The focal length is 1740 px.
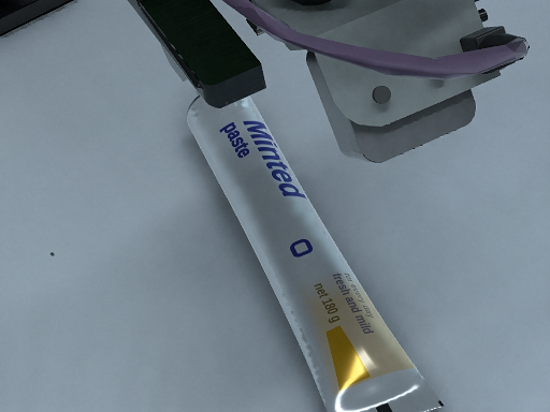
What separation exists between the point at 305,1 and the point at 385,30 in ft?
0.091

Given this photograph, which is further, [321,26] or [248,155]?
[248,155]

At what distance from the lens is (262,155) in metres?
0.820

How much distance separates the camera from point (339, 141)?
561 millimetres

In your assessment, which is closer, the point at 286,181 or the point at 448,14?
the point at 448,14

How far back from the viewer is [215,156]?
0.831 m

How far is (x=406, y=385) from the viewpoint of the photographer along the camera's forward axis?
760mm

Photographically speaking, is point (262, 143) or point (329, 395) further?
point (262, 143)

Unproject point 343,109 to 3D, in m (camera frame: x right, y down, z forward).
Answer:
(0.021, -0.030, 0.538)

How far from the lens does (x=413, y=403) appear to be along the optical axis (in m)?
0.755

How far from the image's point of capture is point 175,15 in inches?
23.55

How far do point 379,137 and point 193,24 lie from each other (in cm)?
8.8

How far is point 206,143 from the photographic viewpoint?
2.744ft

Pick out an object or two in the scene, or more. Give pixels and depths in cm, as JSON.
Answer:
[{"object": "silver white toothpaste tube", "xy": [360, 378], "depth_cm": 75.6}]

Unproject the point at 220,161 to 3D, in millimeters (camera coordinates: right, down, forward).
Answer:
(-26, -21, 827)

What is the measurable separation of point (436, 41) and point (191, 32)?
0.302ft

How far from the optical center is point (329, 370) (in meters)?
0.759
